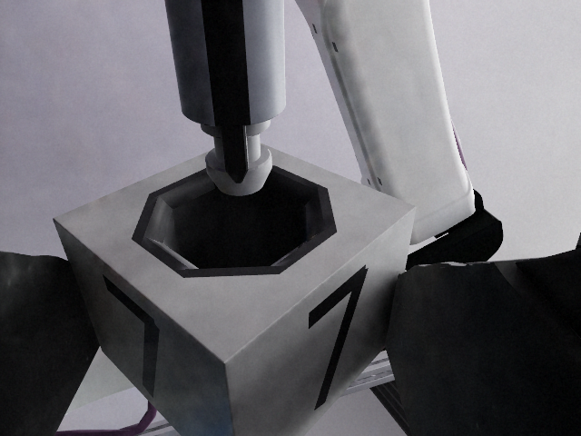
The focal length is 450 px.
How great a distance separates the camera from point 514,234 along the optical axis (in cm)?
70.5

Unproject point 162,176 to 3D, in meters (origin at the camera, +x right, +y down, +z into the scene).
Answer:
(-0.026, -0.008, 0.091)

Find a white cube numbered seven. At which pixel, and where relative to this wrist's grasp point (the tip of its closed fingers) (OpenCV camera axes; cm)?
(234, 313), offset (0.2, 0.4, -3.9)

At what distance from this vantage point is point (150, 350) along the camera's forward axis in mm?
73

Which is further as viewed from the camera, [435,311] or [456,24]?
[456,24]

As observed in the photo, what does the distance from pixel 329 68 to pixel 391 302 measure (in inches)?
7.03

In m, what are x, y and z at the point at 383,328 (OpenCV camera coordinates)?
(0.019, 0.023, 0.094)

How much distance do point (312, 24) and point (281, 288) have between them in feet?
0.654

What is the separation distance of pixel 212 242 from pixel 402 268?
40 mm

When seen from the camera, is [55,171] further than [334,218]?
Yes

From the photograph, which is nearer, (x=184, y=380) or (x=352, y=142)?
(x=184, y=380)

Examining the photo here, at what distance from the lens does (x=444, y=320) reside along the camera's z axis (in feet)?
0.217

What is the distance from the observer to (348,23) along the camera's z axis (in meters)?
0.207

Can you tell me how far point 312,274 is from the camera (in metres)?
0.067

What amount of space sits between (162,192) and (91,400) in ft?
0.819

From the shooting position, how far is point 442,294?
6.6 cm

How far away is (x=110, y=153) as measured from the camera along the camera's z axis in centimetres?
51.8

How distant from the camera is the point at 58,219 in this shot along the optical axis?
0.079 meters
